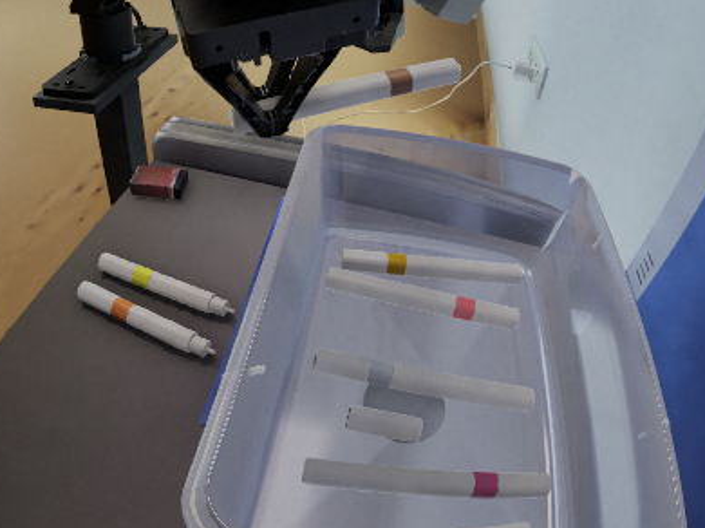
viewer distance to the surface at column 212, row 333:
30.6cm
the white marker seen at column 154, row 324 z-depth:
28.9cm
the surface at column 543, row 489 or the surface at column 145, row 225 in front:
the surface at column 543, row 489
depth reading for the surface at column 8, row 409:
24.1cm
distance camera to the surface at column 398, row 18:
34.4cm
